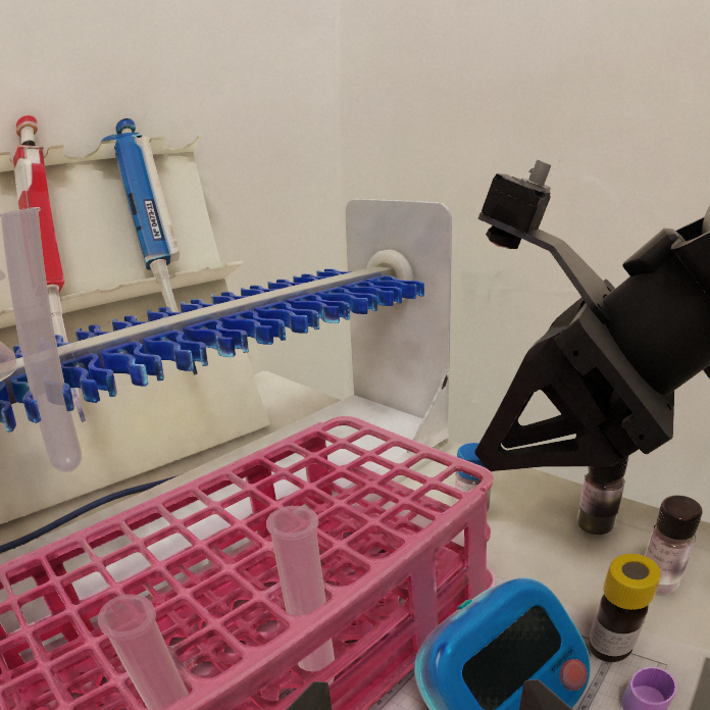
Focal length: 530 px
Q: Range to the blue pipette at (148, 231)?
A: ~36.3 centimeters.
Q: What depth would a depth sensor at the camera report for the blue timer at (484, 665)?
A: ~16.8 centimeters.
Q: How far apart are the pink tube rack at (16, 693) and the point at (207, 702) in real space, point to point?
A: ~9.7 centimeters.
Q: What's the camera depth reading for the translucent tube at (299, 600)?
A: ~16.6 centimeters.
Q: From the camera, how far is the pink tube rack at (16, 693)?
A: ~15.1 centimeters.
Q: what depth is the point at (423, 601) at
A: ~20.5 centimeters.
